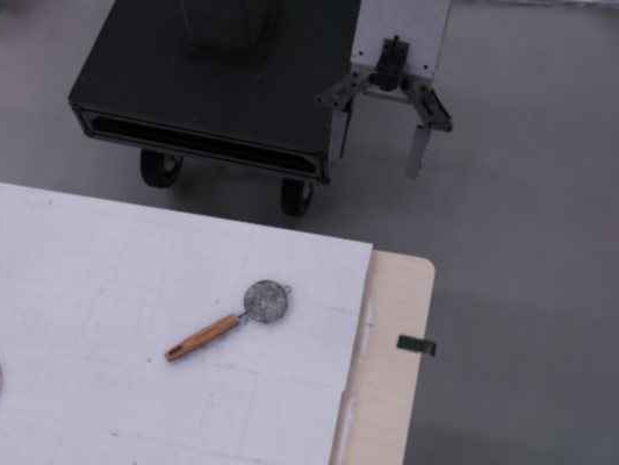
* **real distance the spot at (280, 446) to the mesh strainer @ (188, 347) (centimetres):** 20
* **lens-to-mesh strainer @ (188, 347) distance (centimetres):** 123
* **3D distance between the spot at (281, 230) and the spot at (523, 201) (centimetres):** 92
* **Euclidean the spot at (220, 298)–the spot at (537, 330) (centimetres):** 90
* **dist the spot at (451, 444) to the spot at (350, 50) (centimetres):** 87
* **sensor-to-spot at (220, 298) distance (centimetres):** 128
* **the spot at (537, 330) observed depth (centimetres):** 189
